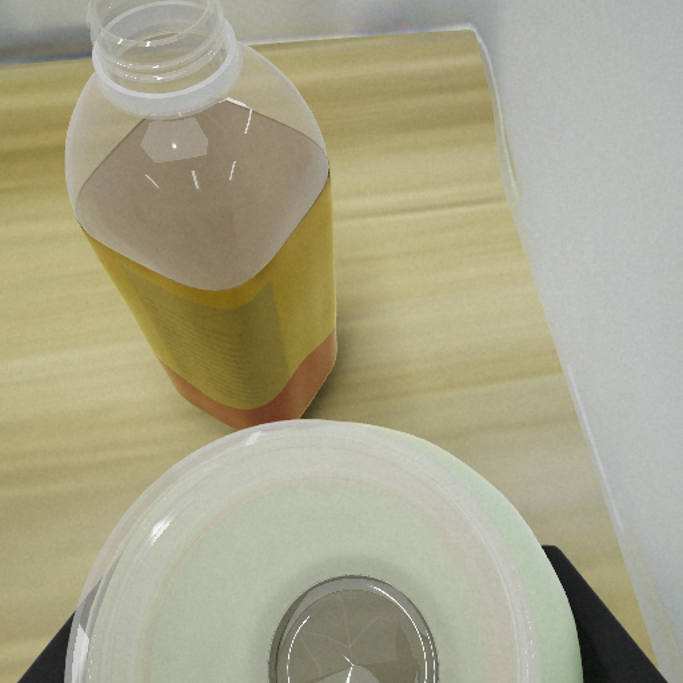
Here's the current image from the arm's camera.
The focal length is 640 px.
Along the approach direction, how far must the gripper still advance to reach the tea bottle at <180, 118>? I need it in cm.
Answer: 6.8 cm
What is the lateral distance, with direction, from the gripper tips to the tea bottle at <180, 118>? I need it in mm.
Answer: left by 32 mm
